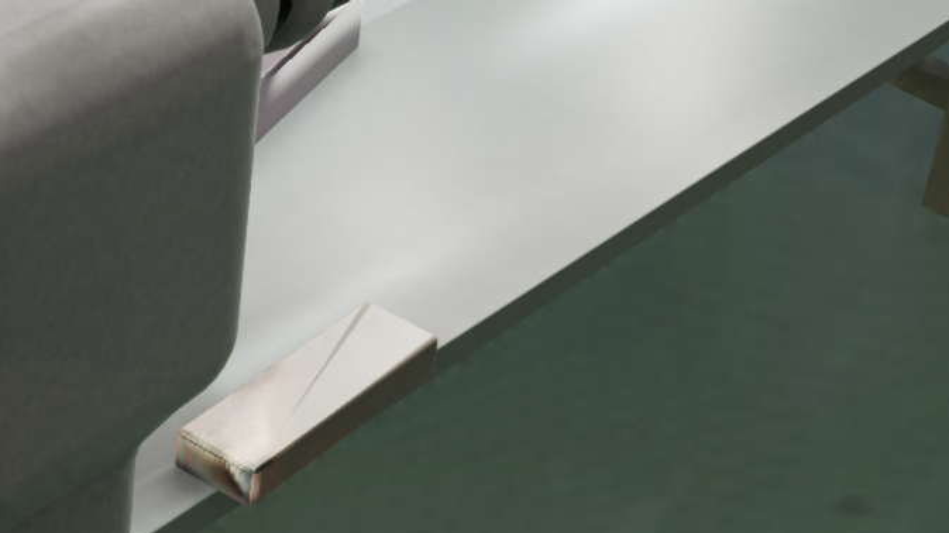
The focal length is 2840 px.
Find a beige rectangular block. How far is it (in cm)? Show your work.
Location: (382, 343)
Edges: (277, 361), (335, 442)
Apparent size = √((335 - 277)² + (442 - 361)²) = 100 px
Physical size ≈ 6.7 cm
Depth = focal length × physical size / apparent size = 2840 × 6.7 / 100 = 190.3 cm
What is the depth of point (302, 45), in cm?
211.2
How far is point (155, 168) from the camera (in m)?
1.164
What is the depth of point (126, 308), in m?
1.191
